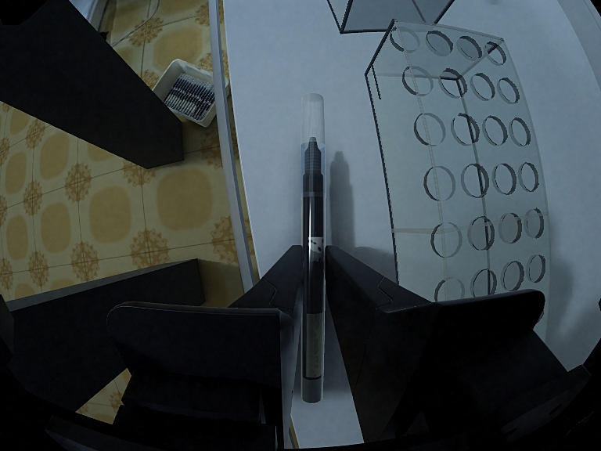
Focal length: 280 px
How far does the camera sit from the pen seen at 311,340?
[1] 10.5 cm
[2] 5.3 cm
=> 1
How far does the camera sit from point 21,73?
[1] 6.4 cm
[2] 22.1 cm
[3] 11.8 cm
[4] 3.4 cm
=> 2
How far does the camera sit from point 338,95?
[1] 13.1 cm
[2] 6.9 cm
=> 1
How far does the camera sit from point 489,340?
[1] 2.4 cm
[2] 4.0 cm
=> 2
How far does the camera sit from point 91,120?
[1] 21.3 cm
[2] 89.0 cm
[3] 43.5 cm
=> 3
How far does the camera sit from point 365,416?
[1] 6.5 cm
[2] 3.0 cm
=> 1
